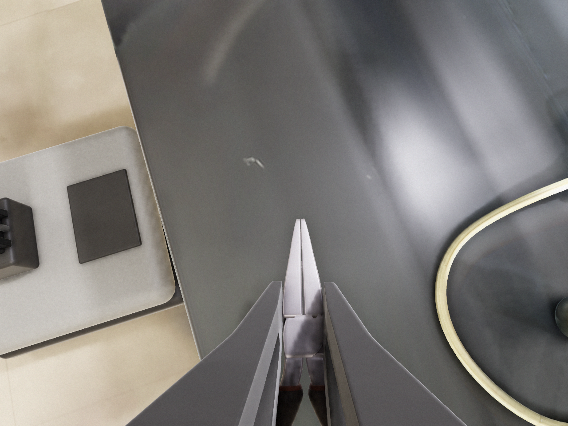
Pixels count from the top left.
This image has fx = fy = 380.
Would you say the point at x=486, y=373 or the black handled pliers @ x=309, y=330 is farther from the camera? the point at x=486, y=373
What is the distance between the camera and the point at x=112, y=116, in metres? 1.191 metres
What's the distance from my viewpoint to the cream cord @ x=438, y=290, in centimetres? 16.4 centimetres
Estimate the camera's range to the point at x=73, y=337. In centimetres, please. 94.7 centimetres
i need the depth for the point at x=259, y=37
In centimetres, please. 20.7 centimetres
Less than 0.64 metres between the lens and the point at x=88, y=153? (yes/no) no
